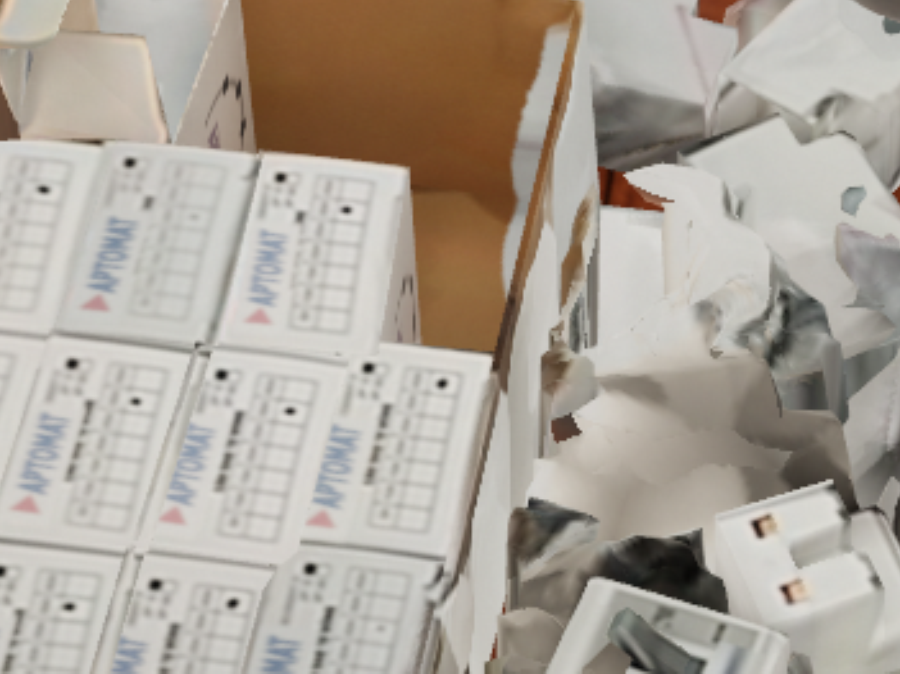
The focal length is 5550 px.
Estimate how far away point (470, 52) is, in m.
1.30
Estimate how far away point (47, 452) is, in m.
1.20
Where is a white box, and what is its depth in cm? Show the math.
Position in the image: (391, 398)
Edges: (328, 438), (468, 462)
Span in pixels = sqrt((468 - 328)^2 + (462 - 438)^2) = 142 px
Physical span ≈ 3.1 cm
Depth = focal length * physical span / span in pixels = 5550 * 3.1 / 142 = 121.2 cm
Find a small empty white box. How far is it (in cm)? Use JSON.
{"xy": [162, 75], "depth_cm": 132.4}
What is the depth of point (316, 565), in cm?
118.2
